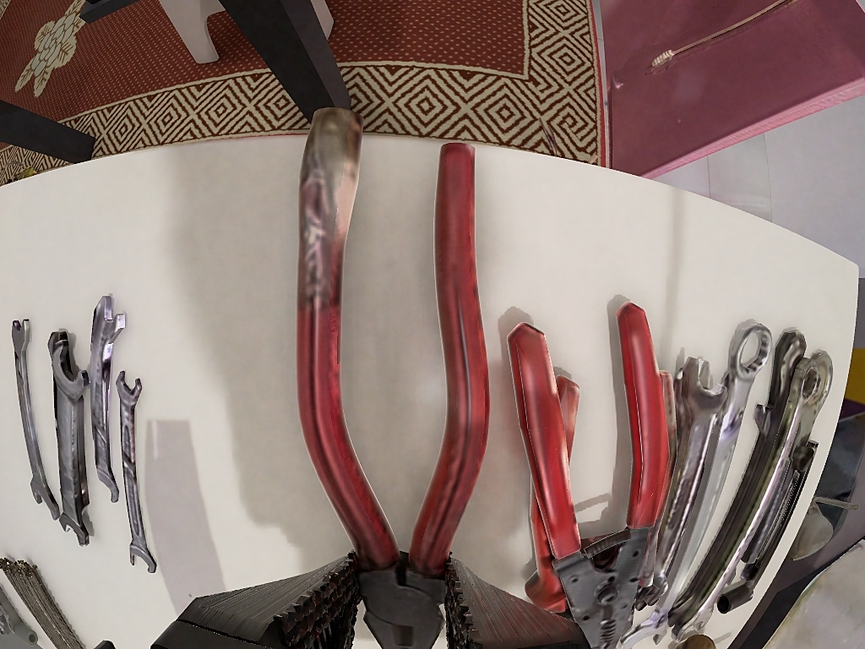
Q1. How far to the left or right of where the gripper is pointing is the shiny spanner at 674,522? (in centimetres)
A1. Right: 12cm

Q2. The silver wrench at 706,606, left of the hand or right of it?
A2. Right

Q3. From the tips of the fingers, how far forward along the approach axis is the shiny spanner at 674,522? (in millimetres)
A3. 8mm

